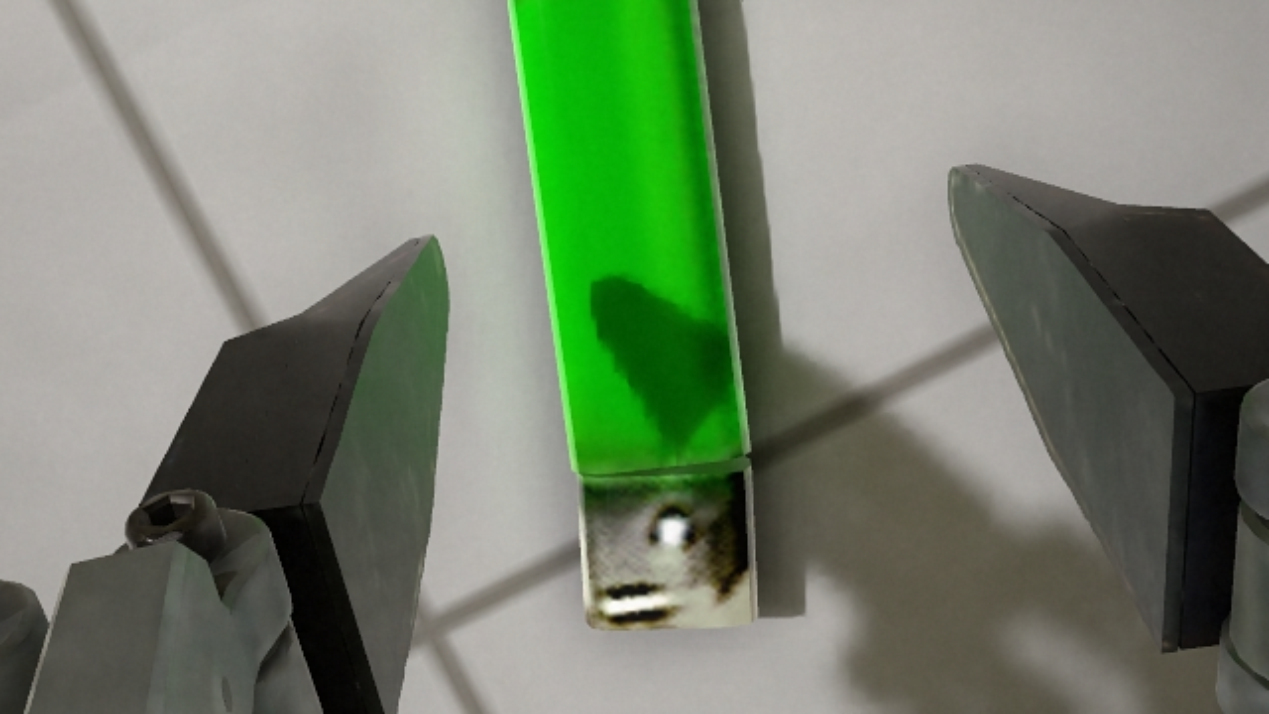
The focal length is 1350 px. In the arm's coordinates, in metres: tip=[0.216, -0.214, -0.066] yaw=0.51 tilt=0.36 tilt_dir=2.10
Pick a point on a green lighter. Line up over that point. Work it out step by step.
Green lighter: pixel (623, 159)
Going straight down, the gripper lands at: (690, 217)
Error right in the picture ~ -0.007 m
Error up in the picture ~ 0.008 m
Picture right, in the arm's axes = (cos(yaw), sin(yaw)) = (cos(0.51), sin(0.51)) = (0.873, 0.488)
Picture up, in the arm's axes = (-sin(yaw), cos(yaw)) = (-0.488, 0.873)
Move = error right * picture right + error up * picture up = -0.007 * (0.873, 0.488) + 0.008 * (-0.488, 0.873) = (-0.010, 0.004) m
New position = tip + move = (0.216, -0.214) + (-0.010, 0.004) = (0.206, -0.210) m
Distance to move = sqrt((-0.010)**2 + 0.004**2) = 0.011 m
Already lined up (within 0.02 m)? 0.011 < 0.02, so yes
